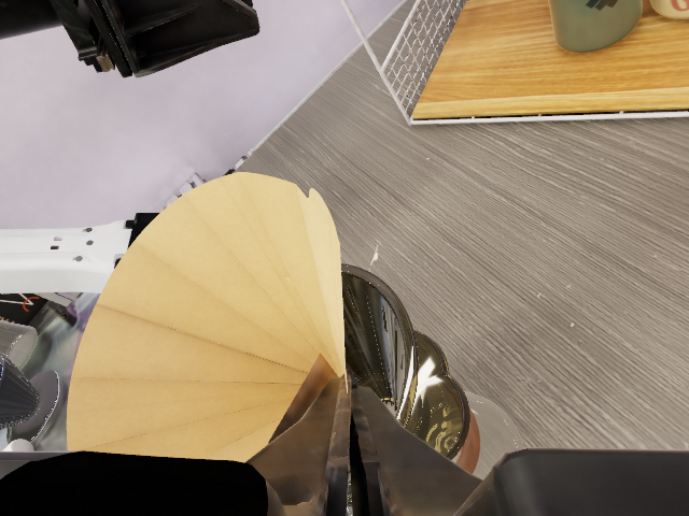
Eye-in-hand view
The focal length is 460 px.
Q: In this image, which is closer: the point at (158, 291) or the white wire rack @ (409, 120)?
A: The point at (158, 291).
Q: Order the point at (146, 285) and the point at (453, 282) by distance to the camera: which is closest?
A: The point at (146, 285).
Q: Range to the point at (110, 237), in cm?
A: 42.4 cm.
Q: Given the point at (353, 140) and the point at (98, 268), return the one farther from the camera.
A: The point at (353, 140).
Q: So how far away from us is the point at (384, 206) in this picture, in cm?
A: 50.3 cm.
